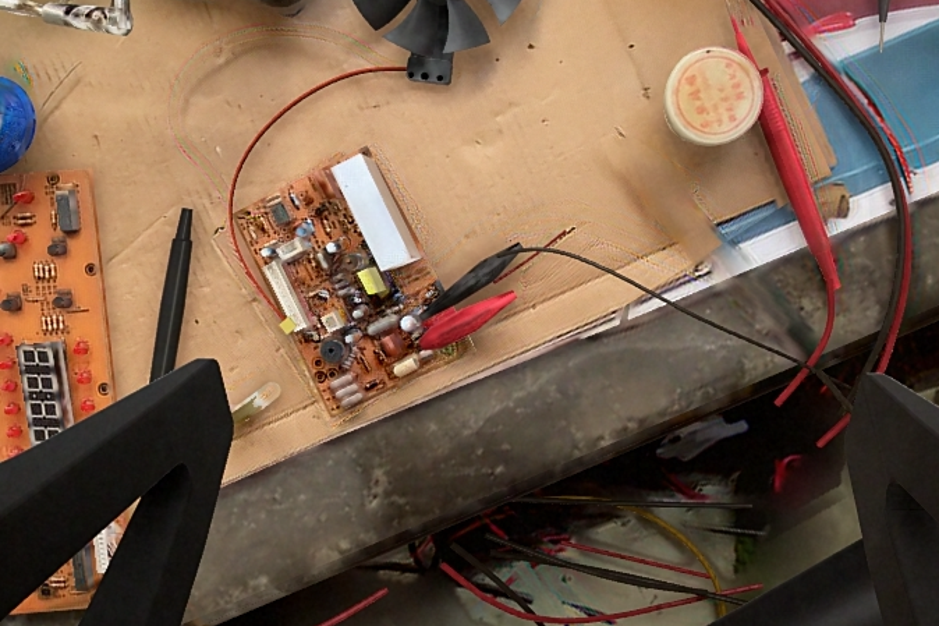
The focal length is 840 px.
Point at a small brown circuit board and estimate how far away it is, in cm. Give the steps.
Position in the image: (330, 287)
Edge pixels: (341, 158), (443, 366)
Size in the image = √((443 − 341)² + (366 − 158)²) = 232 px
Real size ≈ 11.4 cm
Depth = focal length × real size / size in the image = 840 × 11.4 / 232 = 41.3 cm
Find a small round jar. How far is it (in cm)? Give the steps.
Position in the image: (705, 103)
Edge pixels: (663, 96), (763, 96)
Size in the image = 763 − 663 = 100 px
Real size ≈ 4.4 cm
Depth = focal length × real size / size in the image = 840 × 4.4 / 100 = 37.0 cm
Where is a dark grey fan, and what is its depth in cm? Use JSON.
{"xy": [432, 42], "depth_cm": 40.5}
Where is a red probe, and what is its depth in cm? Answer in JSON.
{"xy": [793, 184], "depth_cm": 40.3}
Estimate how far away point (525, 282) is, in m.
0.42
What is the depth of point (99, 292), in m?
0.42
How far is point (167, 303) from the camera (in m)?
0.41
